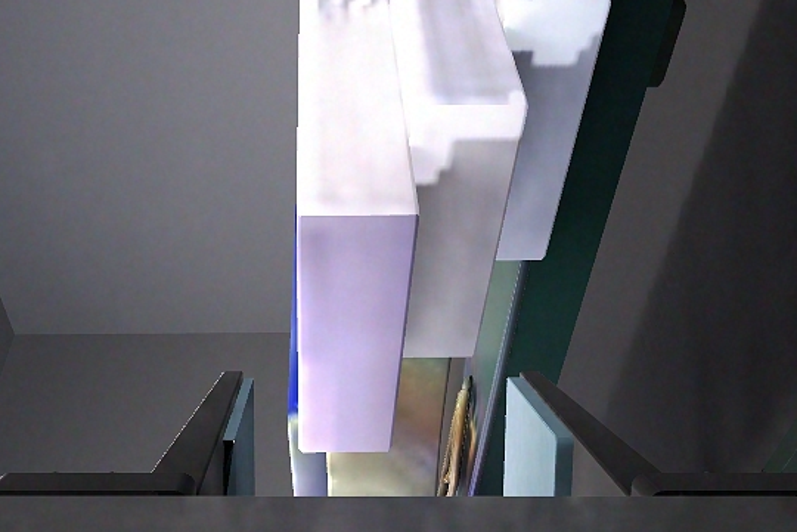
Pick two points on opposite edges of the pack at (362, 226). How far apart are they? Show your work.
True span ≈ 3.0 cm
Opposite edges: (297, 226), (418, 226)
Span in pixels = 418 − 297 = 121 px
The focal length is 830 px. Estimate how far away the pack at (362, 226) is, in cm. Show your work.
Depth = focal length × true span / span in pixels = 830 × 3.0 / 121 = 20.6 cm
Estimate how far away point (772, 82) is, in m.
1.488
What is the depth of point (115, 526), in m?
0.091
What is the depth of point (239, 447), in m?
0.149
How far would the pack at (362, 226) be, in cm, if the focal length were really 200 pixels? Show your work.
Depth = focal length × true span / span in pixels = 200 × 3.0 / 121 = 5.0 cm
